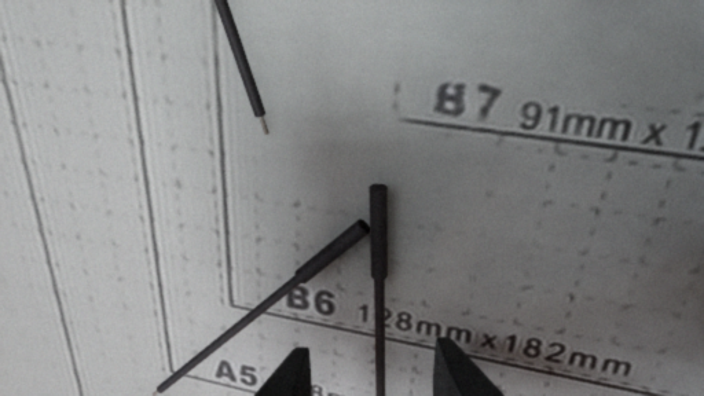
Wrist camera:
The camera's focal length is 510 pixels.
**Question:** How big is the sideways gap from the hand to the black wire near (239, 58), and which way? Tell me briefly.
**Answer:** That's 27mm to the left.

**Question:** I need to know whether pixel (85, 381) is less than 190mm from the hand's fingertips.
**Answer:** Yes

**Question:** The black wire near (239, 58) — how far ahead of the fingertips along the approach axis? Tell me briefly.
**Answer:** Still 19mm.

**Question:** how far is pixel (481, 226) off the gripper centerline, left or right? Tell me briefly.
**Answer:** Roughly 22mm to the right.

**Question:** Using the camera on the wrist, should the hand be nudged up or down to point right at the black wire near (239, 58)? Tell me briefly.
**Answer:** Up, as the camera sees it.

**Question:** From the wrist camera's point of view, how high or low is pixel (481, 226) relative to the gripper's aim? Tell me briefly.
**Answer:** 29mm up in the wrist view.

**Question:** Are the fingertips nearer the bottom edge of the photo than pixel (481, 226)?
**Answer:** Yes.

